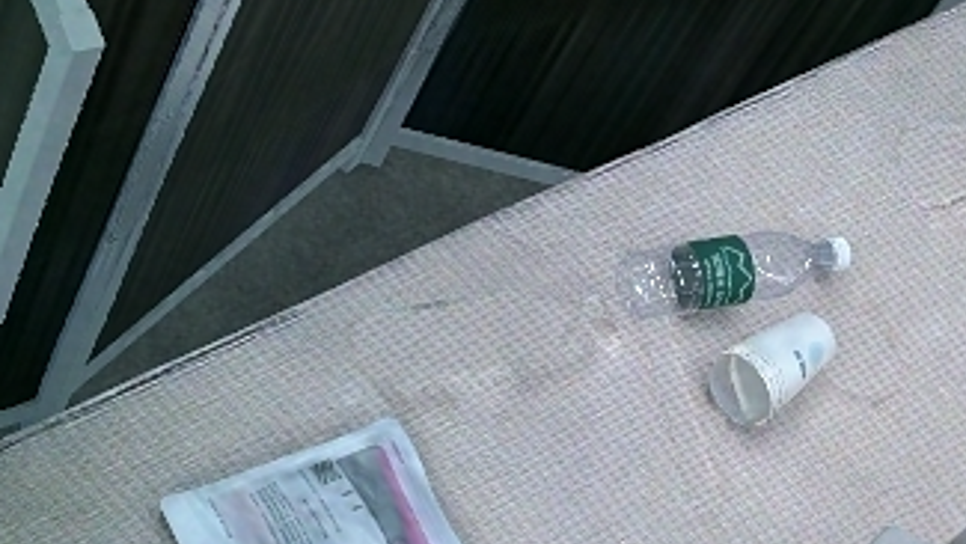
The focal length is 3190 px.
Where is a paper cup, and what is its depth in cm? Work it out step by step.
Location: (732, 376)
Endpoints: (728, 348), (765, 422)
Apparent size = sqrt((765 - 728)^2 + (422 - 348)^2) = 83 px
Real size ≈ 7.6 cm
Distance = focal length * real size / apparent size = 3190 * 7.6 / 83 = 292.1 cm
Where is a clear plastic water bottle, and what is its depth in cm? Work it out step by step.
Location: (720, 266)
Endpoints: (719, 238), (730, 305)
Apparent size = sqrt((730 - 719)^2 + (305 - 238)^2) = 68 px
Real size ≈ 6.0 cm
Distance = focal length * real size / apparent size = 3190 * 6.0 / 68 = 281.5 cm
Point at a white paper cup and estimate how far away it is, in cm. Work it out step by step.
Location: (786, 349)
Endpoints: (776, 324), (811, 378)
Apparent size = sqrt((811 - 776)^2 + (378 - 324)^2) = 64 px
Real size ≈ 5.7 cm
Distance = focal length * real size / apparent size = 3190 * 5.7 / 64 = 284.1 cm
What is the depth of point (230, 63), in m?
2.887
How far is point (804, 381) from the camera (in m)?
2.793
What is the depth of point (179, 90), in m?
2.801
